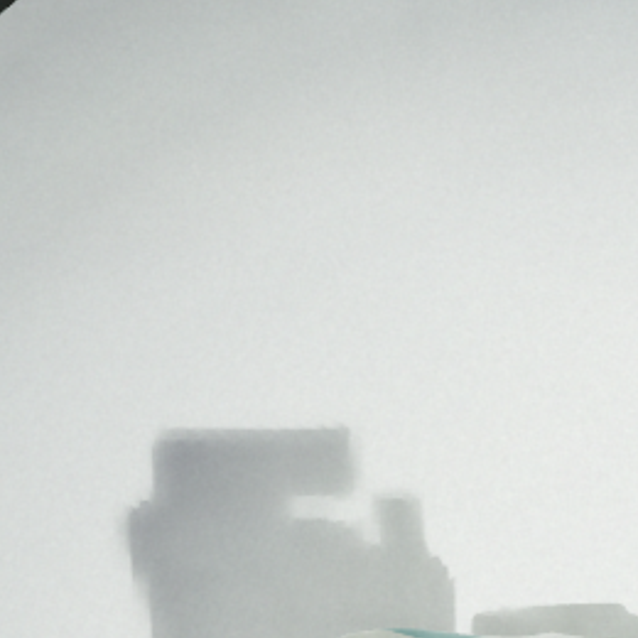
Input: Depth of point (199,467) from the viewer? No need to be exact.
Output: Depth: 41 cm.
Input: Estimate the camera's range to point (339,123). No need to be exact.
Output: About 50 cm.
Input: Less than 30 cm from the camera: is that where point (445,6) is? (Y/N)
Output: N
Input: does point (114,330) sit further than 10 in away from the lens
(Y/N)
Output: Y
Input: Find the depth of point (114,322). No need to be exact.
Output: I'd estimate 46 cm.
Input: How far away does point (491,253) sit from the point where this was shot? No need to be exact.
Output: Close to 44 cm.
